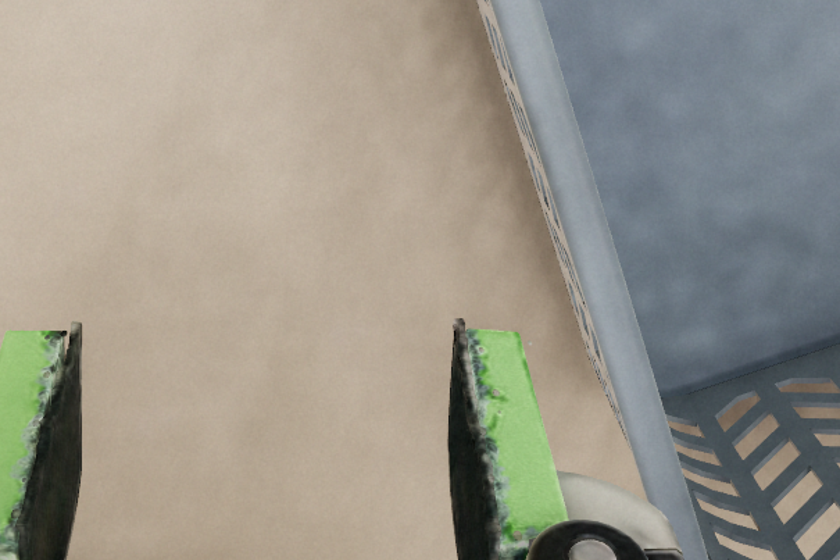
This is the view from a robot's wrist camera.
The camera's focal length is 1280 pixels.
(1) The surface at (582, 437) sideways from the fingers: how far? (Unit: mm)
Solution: right by 78
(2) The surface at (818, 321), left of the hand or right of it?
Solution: right
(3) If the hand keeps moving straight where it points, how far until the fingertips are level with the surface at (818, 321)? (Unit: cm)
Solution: 13
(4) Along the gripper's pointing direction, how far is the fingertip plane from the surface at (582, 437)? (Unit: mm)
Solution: 125
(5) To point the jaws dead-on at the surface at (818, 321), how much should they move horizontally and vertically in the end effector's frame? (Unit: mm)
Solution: right by 138, down by 83
